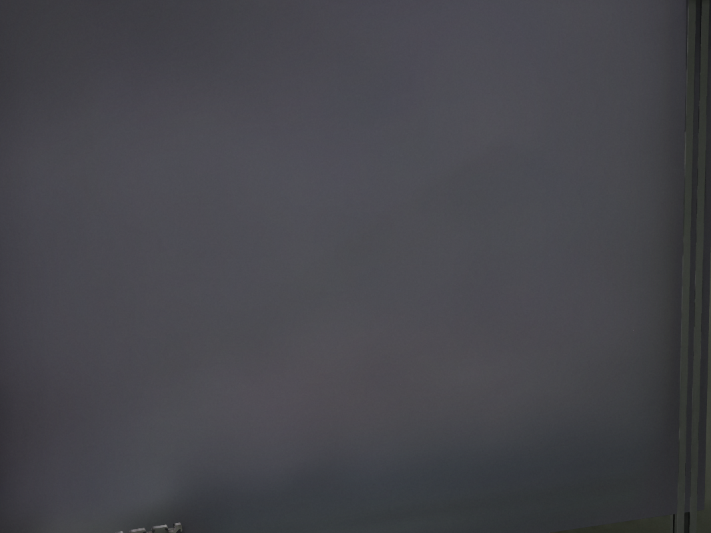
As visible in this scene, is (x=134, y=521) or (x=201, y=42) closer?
(x=201, y=42)

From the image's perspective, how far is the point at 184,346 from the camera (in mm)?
4233

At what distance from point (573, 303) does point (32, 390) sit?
2.458ft

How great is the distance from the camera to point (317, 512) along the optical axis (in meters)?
4.389

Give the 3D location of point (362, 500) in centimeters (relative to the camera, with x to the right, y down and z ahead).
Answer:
(0.9, 32.4, 439.6)

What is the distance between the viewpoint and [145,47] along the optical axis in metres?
4.034

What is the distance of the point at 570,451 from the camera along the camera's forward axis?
444.0 centimetres

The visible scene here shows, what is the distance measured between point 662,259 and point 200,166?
0.675 meters

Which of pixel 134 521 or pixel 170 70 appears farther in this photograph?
pixel 134 521

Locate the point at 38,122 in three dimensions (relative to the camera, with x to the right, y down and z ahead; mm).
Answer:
(-404, -184, 4048)

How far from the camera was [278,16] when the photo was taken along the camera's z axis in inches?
159.84

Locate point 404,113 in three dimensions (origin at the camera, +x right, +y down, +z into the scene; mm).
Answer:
(65, -201, 4165)

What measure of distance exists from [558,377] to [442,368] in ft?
0.556

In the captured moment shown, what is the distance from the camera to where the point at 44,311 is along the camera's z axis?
4.161 m

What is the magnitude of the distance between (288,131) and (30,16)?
1.267ft

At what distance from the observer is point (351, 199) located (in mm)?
4198

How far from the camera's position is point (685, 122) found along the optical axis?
14.009ft

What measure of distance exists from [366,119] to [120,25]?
0.362 meters

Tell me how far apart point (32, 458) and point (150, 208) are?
0.388 metres

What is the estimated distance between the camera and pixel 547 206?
4270mm
